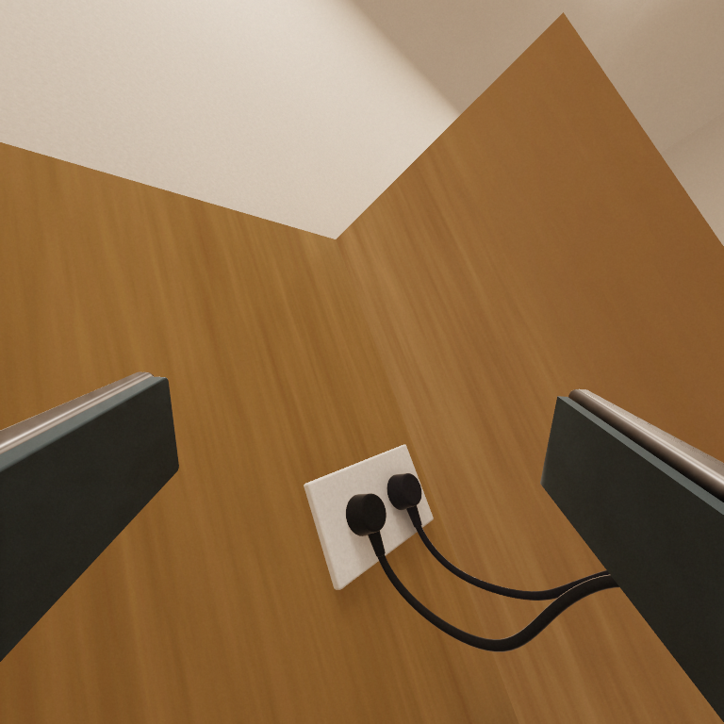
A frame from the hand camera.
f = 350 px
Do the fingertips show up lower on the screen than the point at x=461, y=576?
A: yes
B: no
B
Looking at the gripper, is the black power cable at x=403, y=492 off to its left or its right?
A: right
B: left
A
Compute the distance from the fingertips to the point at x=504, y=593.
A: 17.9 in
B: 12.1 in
B
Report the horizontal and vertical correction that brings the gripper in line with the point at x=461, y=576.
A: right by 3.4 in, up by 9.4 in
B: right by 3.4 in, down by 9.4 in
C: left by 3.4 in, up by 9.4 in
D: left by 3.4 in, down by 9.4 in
B
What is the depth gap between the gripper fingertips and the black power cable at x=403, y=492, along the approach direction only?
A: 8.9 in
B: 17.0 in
A
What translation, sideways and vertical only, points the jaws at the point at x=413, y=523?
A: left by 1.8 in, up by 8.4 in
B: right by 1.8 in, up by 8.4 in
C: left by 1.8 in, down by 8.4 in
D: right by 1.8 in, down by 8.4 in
D
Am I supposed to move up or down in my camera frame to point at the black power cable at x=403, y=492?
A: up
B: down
B
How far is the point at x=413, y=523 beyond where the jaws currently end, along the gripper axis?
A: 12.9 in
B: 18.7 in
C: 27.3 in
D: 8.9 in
D
